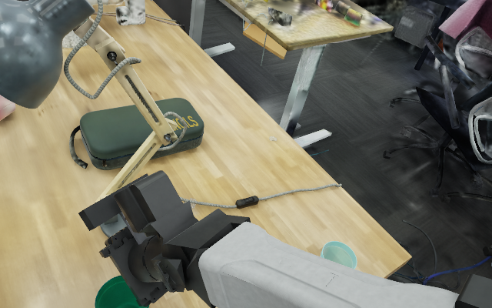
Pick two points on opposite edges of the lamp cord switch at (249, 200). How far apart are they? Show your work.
Real size ≈ 6.2 cm
Edges: (236, 205), (259, 198)
Apparent size = √((259 - 236)² + (205 - 198)²) = 24 px
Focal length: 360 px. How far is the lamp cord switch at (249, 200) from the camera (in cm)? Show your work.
Distance = focal length × real size / apparent size = 360 × 6.2 / 24 = 93.0 cm
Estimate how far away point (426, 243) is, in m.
1.899
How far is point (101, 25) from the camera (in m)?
1.439
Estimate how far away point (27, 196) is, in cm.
81.5
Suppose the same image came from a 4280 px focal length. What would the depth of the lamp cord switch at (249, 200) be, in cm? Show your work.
Distance = focal length × real size / apparent size = 4280 × 6.2 / 24 = 1105.7 cm
